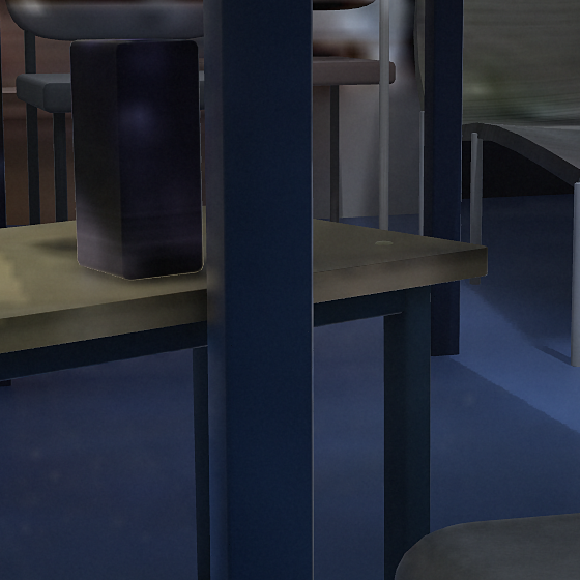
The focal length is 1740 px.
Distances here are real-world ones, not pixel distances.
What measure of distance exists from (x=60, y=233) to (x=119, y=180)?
8.19 inches

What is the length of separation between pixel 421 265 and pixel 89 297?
8.82 inches

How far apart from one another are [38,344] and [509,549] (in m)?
0.294

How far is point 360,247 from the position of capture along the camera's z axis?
43.25 inches

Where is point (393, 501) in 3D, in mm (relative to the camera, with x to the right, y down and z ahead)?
(67, 137, 1121)

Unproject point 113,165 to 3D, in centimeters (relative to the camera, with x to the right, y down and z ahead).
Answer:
(-10.0, -7.0, 97.9)

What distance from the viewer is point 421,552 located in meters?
1.000

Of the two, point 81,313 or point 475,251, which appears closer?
point 81,313

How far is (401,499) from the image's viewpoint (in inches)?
43.88

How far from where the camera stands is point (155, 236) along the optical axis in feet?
3.235

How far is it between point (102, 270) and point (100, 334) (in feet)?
0.317

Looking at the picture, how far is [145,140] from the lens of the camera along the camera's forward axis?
97.4cm

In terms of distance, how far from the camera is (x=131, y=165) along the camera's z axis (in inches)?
38.25

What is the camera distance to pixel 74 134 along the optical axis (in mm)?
1018

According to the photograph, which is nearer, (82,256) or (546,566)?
(546,566)

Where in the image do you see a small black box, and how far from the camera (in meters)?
(148, 179), 0.978 meters

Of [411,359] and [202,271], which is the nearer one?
[202,271]

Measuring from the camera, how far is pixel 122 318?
3.037 feet
